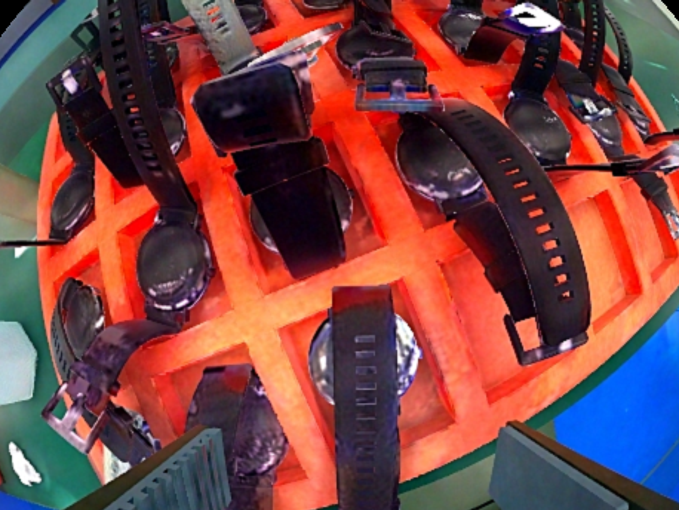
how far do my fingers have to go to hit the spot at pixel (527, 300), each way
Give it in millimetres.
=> 57 mm right, then 46 mm up, then 16 mm forward
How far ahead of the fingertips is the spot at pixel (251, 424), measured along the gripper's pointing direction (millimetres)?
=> about 43 mm
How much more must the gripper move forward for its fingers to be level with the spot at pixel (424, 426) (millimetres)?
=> about 53 mm
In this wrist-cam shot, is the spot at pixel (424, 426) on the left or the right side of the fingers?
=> right
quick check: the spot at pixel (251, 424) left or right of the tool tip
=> left
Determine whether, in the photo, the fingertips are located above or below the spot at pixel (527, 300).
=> below
